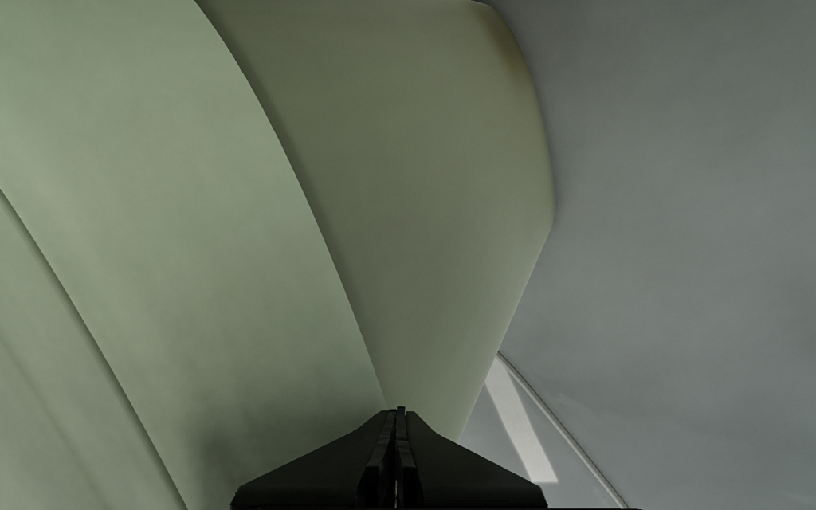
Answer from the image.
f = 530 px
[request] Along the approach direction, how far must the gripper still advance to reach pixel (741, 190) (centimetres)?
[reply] Approx. 26.5 centimetres.
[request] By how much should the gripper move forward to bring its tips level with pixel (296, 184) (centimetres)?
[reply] That'd be 0.6 centimetres.
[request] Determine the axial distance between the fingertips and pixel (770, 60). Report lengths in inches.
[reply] Roughly 9.8 inches ahead of the tips.
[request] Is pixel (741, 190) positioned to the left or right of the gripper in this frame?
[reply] Going by the photo, right.
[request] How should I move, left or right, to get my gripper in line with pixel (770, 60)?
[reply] Right, as far as I can tell.
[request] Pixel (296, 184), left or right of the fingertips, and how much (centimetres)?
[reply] My estimate is 2.9 centimetres to the left.
